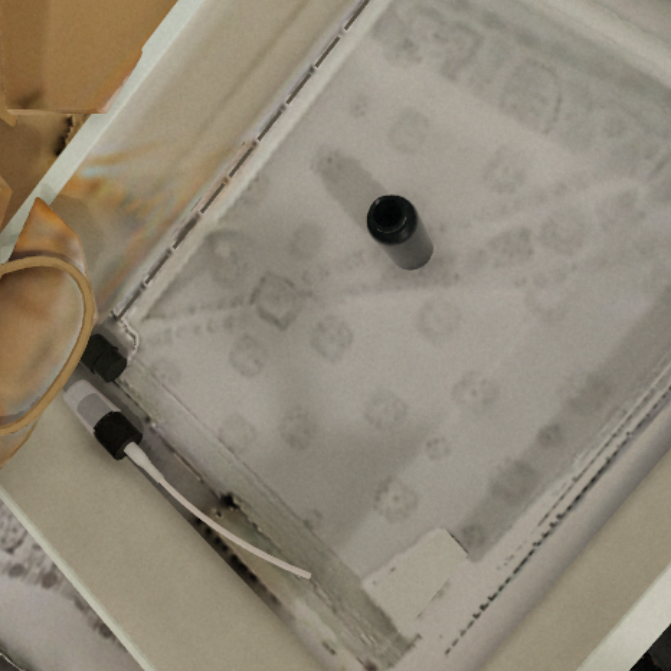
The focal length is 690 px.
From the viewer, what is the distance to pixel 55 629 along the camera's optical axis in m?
0.310

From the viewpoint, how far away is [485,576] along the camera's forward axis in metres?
0.279

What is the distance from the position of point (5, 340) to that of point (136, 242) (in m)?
0.096

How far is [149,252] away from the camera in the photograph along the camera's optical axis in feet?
1.036

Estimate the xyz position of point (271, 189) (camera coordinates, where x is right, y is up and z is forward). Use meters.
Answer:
(-0.030, 0.067, 0.311)

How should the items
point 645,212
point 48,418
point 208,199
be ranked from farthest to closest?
point 208,199 → point 48,418 → point 645,212

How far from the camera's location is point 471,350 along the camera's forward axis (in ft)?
0.938

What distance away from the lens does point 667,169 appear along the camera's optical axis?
0.273m

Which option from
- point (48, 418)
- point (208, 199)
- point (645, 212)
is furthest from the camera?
point (208, 199)

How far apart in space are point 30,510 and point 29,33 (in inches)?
6.67

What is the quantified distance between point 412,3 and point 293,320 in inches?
5.99

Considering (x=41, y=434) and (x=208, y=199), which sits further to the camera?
(x=208, y=199)

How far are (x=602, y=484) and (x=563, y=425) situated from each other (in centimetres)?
2.5

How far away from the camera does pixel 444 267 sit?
29.1 cm

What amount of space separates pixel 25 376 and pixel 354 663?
0.570ft

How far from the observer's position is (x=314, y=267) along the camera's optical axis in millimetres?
303

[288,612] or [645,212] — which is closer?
[645,212]

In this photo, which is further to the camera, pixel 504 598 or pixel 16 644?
pixel 16 644

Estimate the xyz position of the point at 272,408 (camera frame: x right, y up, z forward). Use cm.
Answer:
(-2.8, -3.1, 30.4)

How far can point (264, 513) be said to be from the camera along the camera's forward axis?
301 mm

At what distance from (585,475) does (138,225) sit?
0.680 feet

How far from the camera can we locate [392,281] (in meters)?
0.295

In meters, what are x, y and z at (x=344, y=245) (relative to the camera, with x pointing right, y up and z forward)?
(0.004, 0.040, 0.301)
